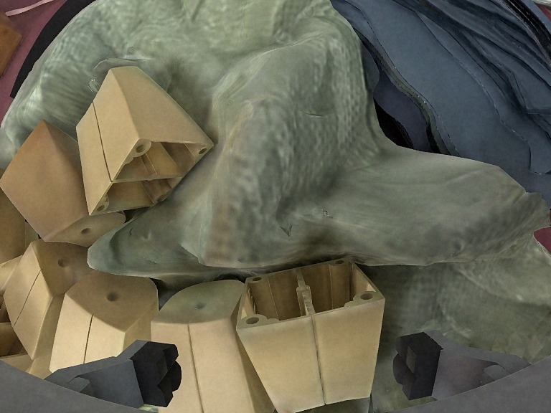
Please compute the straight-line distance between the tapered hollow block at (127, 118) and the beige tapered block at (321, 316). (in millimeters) Looks like 110 mm.
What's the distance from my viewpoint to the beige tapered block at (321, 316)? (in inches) Looks like 3.7 in.
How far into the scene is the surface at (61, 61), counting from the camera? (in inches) That's 4.7 in.
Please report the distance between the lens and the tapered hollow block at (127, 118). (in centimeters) I'd say 10.6 cm.
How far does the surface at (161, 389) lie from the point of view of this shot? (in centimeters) The surface at (161, 389) sits about 7.0 cm away.
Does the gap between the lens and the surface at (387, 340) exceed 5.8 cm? Yes
